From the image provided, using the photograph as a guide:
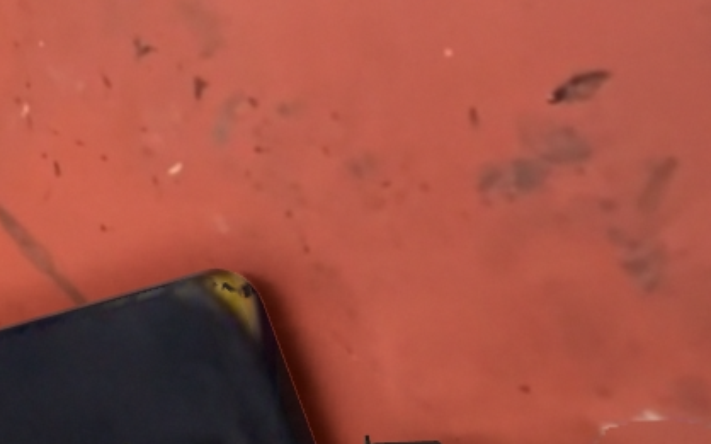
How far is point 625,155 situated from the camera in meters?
0.150

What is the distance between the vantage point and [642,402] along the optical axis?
15.6 centimetres

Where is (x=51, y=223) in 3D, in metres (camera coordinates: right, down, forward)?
(-0.047, 0.000, 0.181)

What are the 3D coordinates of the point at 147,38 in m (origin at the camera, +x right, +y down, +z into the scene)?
(-0.030, -0.027, 0.169)

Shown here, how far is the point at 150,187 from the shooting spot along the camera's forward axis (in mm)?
174

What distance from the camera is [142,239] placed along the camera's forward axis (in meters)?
0.176

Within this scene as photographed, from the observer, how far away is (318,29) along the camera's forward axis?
0.161 m

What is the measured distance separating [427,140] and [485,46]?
15 mm

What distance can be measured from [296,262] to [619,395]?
0.153ft

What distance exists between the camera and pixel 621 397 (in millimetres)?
157

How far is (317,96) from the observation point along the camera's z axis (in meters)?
0.162

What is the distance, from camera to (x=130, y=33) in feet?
0.558

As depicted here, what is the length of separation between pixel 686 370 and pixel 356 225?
4.6 cm

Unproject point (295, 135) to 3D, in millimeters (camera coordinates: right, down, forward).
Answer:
(-8, -12, 165)

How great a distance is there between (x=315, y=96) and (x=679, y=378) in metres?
0.060

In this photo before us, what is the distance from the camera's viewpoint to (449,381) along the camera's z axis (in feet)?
0.538
